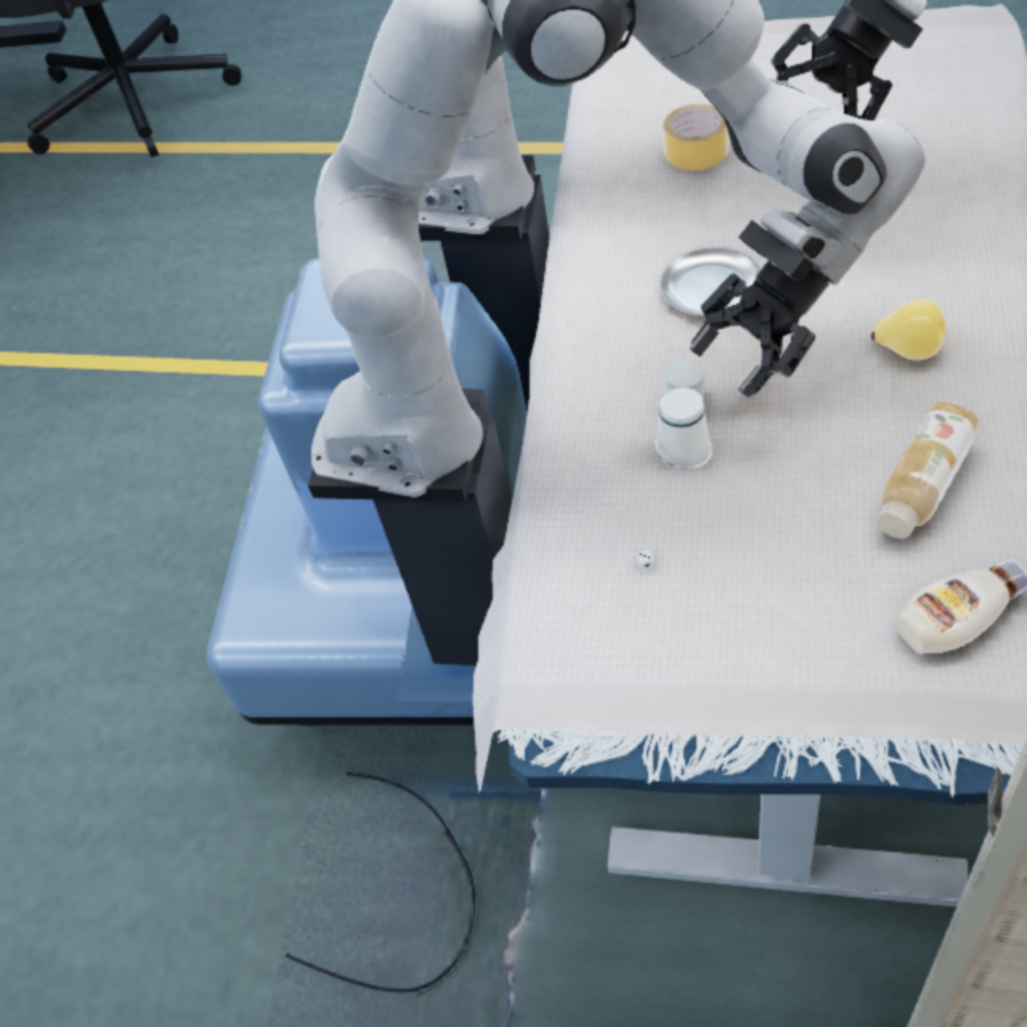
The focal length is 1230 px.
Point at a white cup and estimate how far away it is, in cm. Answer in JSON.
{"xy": [687, 445], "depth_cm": 150.1}
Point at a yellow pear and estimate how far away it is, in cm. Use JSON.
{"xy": [904, 324], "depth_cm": 154.2}
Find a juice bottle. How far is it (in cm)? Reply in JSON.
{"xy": [926, 490], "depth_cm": 138.7}
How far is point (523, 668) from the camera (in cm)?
138.6
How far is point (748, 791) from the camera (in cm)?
128.0
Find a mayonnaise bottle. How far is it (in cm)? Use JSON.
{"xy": [971, 596], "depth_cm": 131.5}
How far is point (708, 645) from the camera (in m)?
1.37
